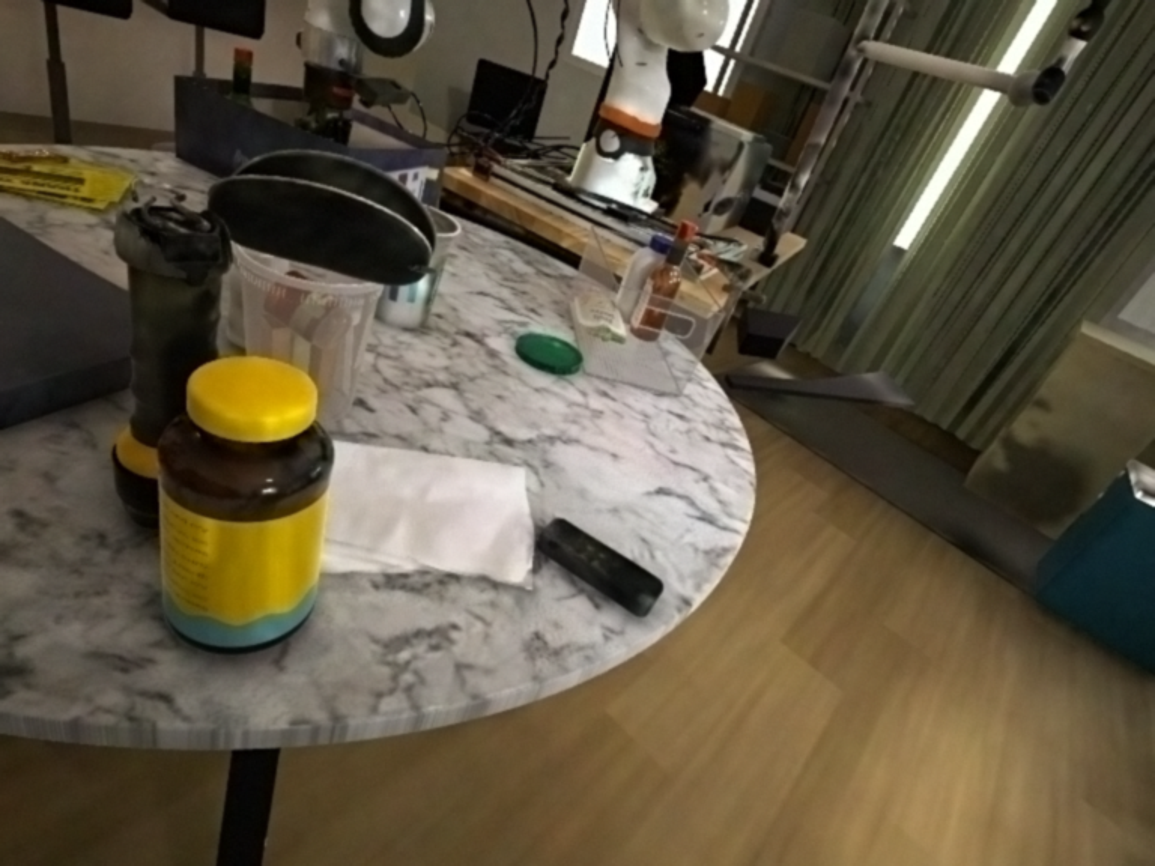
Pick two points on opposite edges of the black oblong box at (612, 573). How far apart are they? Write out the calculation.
Physical size ≈ 10.5 cm
Edge pixels: (543, 527), (655, 602)
Size in the image = √((655 − 543)² + (602 − 527)²) = 135 px
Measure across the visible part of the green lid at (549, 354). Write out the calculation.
Physical size ≈ 8.8 cm
Edge pixels: (516, 343), (581, 365)
Size in the image = √((581 − 516)² + (365 − 343)²) = 69 px
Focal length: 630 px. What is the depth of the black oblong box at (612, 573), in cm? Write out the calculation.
Depth = focal length × physical size / size in the image = 630 × 10.5 / 135 = 49.0 cm
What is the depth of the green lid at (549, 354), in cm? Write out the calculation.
Depth = focal length × physical size / size in the image = 630 × 8.8 / 69 = 80.3 cm
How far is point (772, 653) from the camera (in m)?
1.58
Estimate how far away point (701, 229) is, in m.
1.52
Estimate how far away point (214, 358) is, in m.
0.38
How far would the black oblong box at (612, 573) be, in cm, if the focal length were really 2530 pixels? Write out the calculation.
Depth = focal length × physical size / size in the image = 2530 × 10.5 / 135 = 196.8 cm
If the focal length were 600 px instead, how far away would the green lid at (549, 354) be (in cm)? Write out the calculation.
Depth = focal length × physical size / size in the image = 600 × 8.8 / 69 = 76.5 cm
